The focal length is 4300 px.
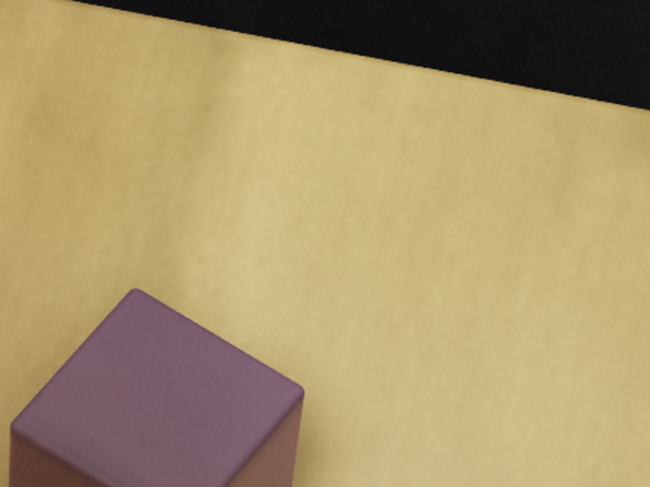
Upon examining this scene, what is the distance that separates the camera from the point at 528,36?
1.519 metres

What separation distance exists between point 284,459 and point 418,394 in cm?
3.2

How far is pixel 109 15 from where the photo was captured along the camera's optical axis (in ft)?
1.884

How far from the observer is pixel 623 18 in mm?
1527

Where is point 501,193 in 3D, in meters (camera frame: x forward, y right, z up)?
(0.561, 0.023, 0.006)

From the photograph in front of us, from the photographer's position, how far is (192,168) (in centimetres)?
56.0

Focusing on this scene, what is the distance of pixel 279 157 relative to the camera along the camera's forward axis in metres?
0.562

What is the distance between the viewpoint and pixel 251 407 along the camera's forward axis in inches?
19.90

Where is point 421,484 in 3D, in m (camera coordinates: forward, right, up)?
(0.532, 0.012, -0.030)

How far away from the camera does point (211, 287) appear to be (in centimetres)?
54.8

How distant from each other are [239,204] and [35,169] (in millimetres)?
27

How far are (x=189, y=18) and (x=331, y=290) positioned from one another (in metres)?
0.969

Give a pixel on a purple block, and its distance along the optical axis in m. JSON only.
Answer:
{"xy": [216, 439], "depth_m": 0.502}

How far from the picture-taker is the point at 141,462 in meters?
0.500
